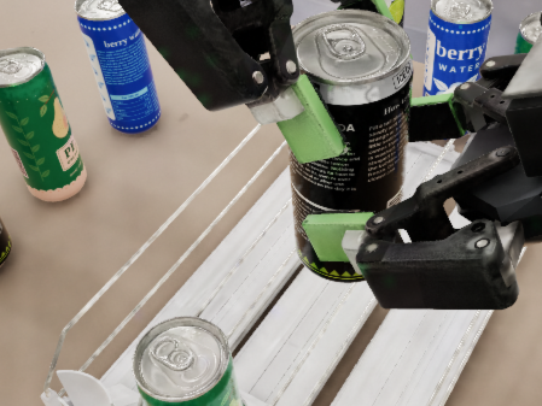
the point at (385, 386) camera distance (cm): 52.9
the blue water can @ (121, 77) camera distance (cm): 69.5
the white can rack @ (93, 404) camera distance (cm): 51.2
